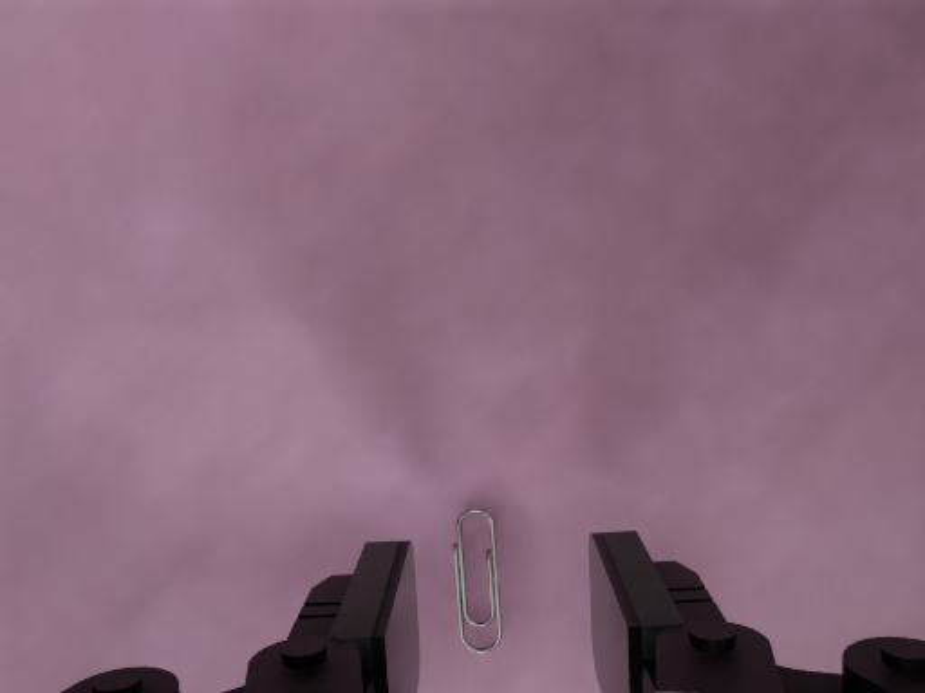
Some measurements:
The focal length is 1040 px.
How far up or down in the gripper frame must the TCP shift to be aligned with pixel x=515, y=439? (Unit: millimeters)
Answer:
Up by 17mm
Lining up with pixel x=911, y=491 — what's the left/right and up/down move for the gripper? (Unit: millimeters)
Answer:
Right by 73mm and up by 8mm
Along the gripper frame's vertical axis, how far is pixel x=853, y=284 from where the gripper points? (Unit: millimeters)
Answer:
Up by 45mm
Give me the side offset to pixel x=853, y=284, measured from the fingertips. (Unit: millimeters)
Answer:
Right by 61mm
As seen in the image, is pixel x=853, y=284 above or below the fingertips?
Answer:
Above
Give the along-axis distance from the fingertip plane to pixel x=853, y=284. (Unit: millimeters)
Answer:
Roughly 37mm
